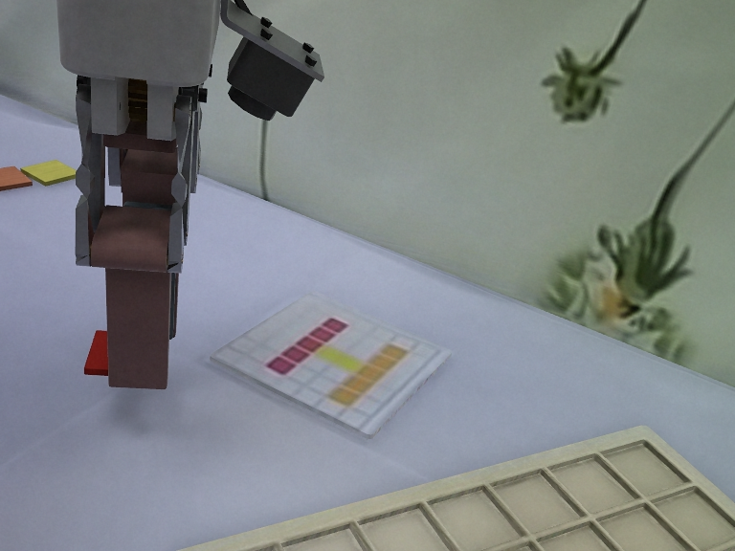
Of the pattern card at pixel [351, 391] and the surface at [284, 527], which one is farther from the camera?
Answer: the pattern card at pixel [351, 391]
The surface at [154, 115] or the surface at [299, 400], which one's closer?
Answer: the surface at [154, 115]
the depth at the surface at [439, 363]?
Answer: approximately 382 mm
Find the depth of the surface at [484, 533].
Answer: approximately 290 mm
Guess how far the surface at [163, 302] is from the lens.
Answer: approximately 274 mm
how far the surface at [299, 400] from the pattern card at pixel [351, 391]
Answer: approximately 25 mm
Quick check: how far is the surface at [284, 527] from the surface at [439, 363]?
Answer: approximately 133 mm
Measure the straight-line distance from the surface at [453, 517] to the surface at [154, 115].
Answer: approximately 179 mm
